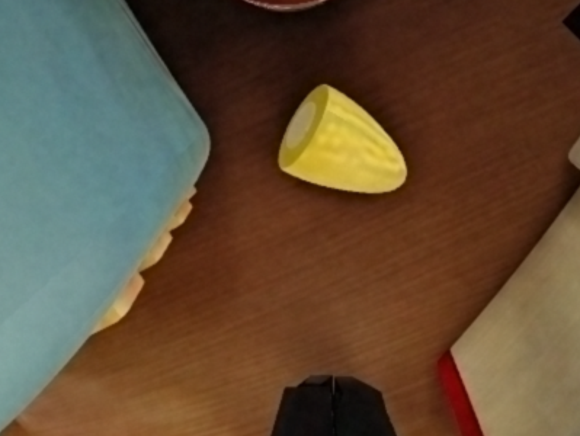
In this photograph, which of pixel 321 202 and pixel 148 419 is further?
pixel 148 419

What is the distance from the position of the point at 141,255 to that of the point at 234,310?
126 millimetres

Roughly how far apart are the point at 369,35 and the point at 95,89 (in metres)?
0.10

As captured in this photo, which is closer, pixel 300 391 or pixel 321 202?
pixel 300 391

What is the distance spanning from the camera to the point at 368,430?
0.09 m

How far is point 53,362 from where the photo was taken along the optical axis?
0.05 metres

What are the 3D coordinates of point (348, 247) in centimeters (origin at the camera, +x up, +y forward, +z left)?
(-1.1, 18.3, -2.2)

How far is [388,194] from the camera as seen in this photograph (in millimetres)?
175

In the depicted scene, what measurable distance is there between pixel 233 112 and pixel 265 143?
0.02 meters

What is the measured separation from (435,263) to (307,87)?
0.09 meters

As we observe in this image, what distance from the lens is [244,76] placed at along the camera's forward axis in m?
0.16

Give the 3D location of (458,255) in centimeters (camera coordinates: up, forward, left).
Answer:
(-1.5, 18.2, -6.7)

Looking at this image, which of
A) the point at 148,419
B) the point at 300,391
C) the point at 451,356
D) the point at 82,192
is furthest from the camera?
the point at 148,419

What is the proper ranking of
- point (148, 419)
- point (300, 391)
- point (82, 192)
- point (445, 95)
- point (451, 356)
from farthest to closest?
point (148, 419) → point (451, 356) → point (445, 95) → point (300, 391) → point (82, 192)

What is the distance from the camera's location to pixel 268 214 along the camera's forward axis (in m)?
0.18

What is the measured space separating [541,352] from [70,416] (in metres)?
0.23

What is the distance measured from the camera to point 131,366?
212 mm

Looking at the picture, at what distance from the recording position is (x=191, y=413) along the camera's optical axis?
221 millimetres

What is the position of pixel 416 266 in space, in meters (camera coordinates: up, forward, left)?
(-0.019, 0.185, -0.050)

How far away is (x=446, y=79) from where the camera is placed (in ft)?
0.52

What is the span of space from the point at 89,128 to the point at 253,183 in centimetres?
10.7

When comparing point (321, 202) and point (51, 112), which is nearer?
point (51, 112)

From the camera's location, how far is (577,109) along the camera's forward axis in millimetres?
158
